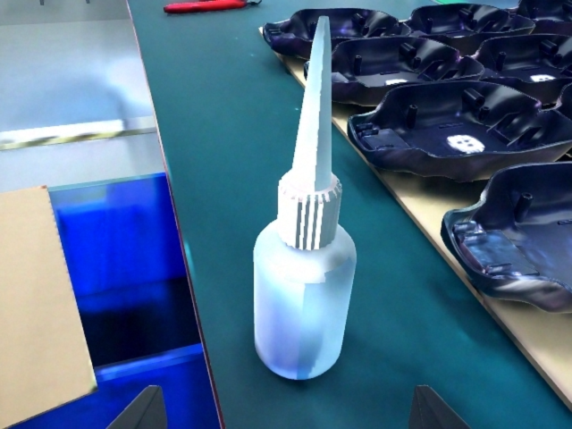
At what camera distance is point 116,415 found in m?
0.653

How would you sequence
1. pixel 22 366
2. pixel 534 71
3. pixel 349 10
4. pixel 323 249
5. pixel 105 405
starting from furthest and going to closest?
pixel 105 405 > pixel 22 366 > pixel 349 10 > pixel 534 71 > pixel 323 249

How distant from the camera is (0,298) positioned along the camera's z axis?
0.656 m

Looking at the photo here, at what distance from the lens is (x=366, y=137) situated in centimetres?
27.0

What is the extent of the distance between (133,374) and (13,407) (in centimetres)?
13.6

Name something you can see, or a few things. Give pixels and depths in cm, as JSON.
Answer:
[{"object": "glue bottle", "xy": [314, 306], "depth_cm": 14.2}]

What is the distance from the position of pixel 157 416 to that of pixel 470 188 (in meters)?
0.218

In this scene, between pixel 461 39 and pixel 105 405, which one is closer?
pixel 461 39

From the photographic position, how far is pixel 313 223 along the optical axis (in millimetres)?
132

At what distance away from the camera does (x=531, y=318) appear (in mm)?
189

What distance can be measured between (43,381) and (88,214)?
1.394 feet

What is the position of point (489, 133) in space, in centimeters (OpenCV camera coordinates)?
(13.2, -5.2, 30.1)

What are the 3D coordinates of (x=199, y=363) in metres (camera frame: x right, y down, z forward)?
(-0.118, 0.203, 0.634)

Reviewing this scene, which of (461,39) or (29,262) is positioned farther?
(29,262)

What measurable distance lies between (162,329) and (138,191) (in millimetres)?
286

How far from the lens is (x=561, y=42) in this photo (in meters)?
0.400

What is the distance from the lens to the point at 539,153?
244mm

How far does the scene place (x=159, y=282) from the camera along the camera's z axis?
1.064 m
